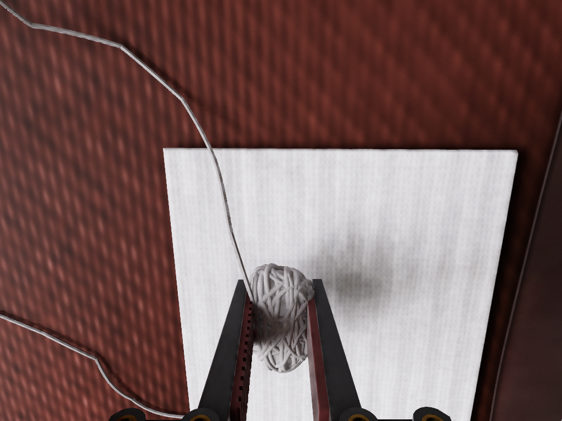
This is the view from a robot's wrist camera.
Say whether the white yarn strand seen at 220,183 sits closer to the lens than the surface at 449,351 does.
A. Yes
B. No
A
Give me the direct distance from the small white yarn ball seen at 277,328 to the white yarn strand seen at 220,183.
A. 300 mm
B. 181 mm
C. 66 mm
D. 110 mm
C
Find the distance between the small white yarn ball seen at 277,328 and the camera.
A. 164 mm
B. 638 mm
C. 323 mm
A
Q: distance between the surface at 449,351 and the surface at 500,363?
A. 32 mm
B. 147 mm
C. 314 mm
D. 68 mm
A
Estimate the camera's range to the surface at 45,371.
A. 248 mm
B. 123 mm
A
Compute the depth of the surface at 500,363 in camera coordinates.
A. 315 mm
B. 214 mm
B
